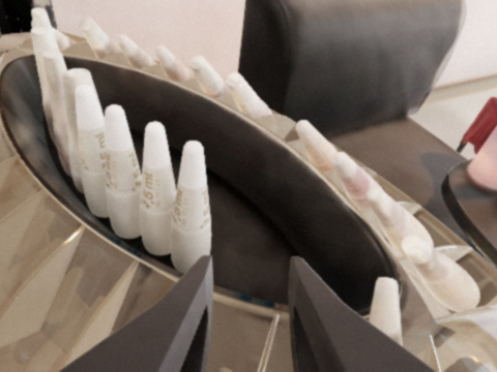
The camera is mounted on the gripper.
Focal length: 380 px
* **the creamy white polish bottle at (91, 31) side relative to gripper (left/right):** left
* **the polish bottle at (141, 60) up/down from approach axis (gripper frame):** up: 2.0 centimetres
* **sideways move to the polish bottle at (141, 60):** left: 9.1 centimetres
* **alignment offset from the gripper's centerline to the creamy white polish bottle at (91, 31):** left: 12.4 centimetres; up: 4.3 centimetres
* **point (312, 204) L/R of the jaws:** right
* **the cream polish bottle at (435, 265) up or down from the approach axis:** down
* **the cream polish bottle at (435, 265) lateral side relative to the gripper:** right
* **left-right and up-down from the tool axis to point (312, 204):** right: 3.8 centimetres; down: 4.5 centimetres
